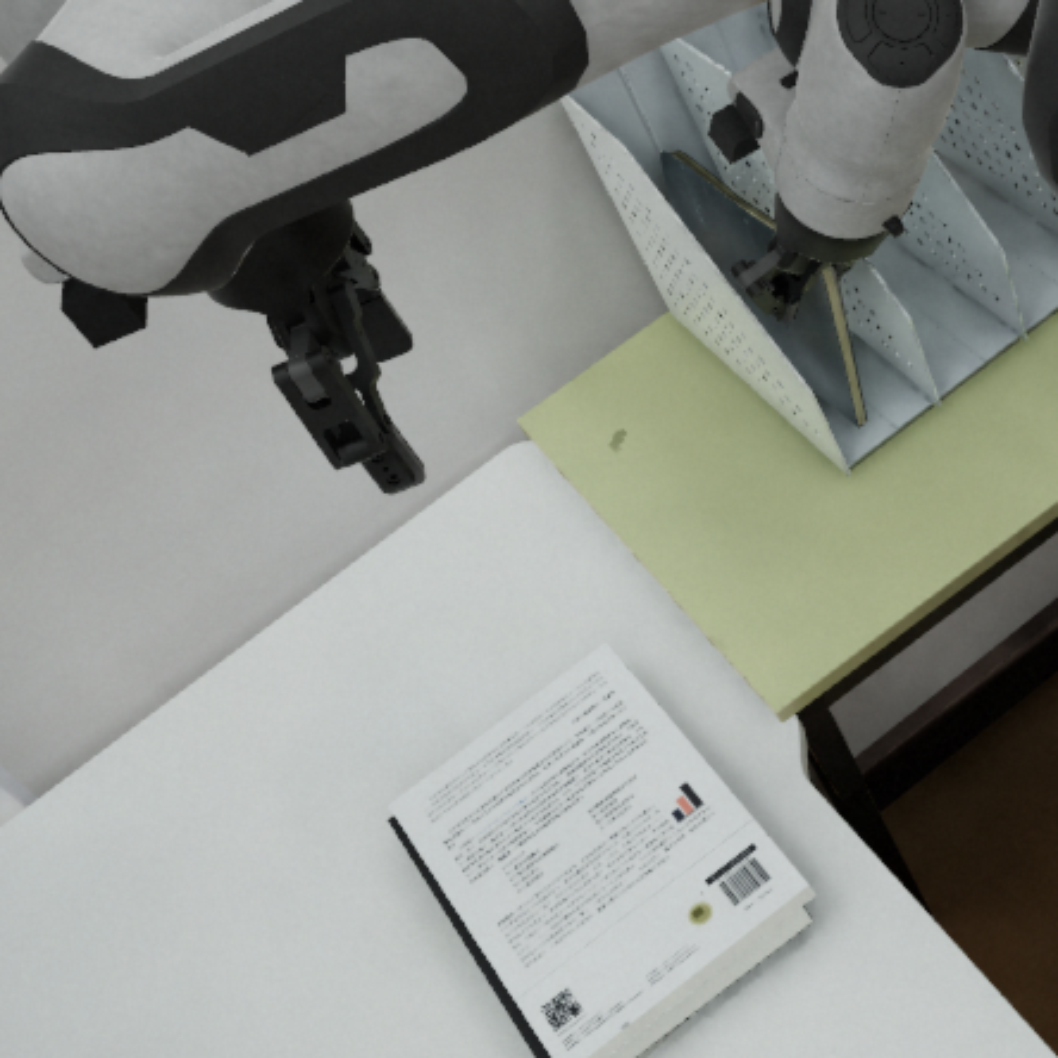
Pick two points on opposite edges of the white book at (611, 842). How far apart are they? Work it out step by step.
Actual span ≈ 18.2 cm
Opposite edges: (478, 946), (709, 767)
Span in the image = √((709 - 478)² + (946 - 767)²) = 292 px
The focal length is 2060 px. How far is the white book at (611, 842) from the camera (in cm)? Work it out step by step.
Depth = focal length × actual span / span in the image = 2060 × 18.2 / 292 = 128.4 cm
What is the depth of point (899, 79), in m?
1.098
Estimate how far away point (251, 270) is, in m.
0.862
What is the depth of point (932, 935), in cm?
123.3
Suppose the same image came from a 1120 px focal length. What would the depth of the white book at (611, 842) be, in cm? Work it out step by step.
Depth = focal length × actual span / span in the image = 1120 × 18.2 / 292 = 69.8 cm
